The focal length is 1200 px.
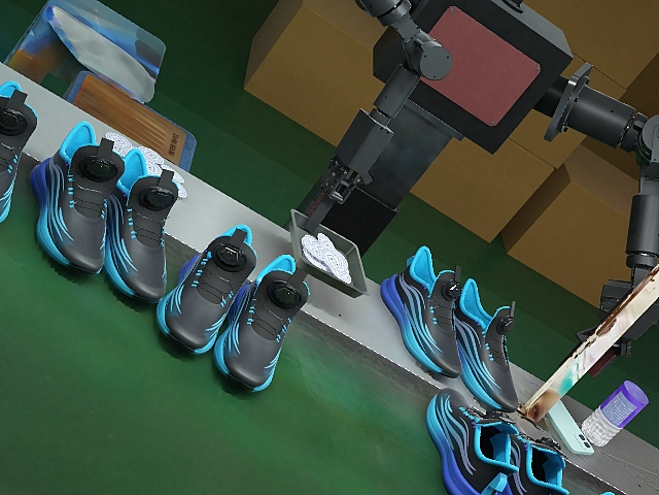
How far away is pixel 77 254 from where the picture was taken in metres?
1.750

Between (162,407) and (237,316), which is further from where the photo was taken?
(237,316)

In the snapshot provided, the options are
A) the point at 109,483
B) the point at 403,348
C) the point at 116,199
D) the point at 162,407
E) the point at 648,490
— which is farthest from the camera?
the point at 648,490

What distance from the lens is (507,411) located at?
2.223 m

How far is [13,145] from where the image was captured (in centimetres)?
177.4

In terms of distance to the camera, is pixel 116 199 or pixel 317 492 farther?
pixel 116 199

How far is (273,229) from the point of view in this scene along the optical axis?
227.0cm

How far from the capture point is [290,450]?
1.780 metres

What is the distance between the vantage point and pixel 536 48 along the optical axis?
2435 mm

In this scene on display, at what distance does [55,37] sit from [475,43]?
102.1 centimetres

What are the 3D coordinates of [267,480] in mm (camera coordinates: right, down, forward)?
(-88, 327, 1693)

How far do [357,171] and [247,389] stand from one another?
1.671 feet

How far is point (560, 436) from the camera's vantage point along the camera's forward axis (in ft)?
7.653

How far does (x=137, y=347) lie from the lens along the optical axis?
1.744 meters

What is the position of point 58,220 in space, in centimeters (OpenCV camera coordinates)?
(-40.1, -4.0, 177.8)

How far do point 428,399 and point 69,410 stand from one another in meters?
0.781

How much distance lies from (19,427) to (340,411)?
0.610 meters
